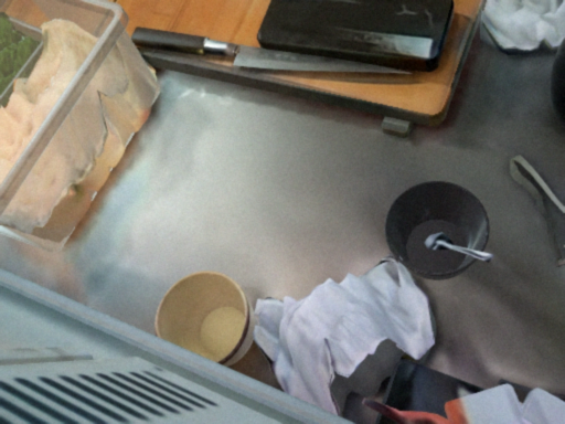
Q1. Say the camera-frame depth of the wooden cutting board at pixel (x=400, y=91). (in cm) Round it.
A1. roughly 65 cm

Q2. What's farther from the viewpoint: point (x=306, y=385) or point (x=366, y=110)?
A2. point (x=366, y=110)

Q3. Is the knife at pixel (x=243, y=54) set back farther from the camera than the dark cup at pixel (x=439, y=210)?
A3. yes

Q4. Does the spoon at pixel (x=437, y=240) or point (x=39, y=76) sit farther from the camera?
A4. point (x=39, y=76)

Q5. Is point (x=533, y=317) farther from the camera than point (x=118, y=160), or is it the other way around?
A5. point (x=118, y=160)

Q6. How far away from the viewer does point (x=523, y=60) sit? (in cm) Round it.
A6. roughly 67 cm

